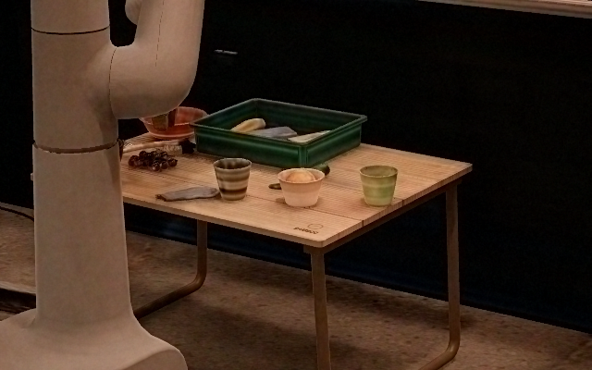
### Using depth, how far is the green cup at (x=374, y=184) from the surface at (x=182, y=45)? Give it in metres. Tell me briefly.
~0.53 metres

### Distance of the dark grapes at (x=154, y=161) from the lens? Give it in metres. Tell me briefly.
The depth is 3.25 metres.

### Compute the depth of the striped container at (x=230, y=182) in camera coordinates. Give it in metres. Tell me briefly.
Estimated at 3.01 metres.

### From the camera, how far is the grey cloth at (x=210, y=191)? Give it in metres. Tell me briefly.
Its depth is about 3.08 metres.

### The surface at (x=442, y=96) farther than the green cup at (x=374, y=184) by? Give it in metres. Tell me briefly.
0.56 metres more distance.

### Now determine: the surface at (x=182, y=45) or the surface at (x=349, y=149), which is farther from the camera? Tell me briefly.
The surface at (x=349, y=149), I'd say.

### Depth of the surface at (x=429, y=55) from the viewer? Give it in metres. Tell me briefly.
About 3.50 metres from the camera.

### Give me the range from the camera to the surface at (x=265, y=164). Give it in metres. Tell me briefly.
Roughly 3.26 metres from the viewpoint.

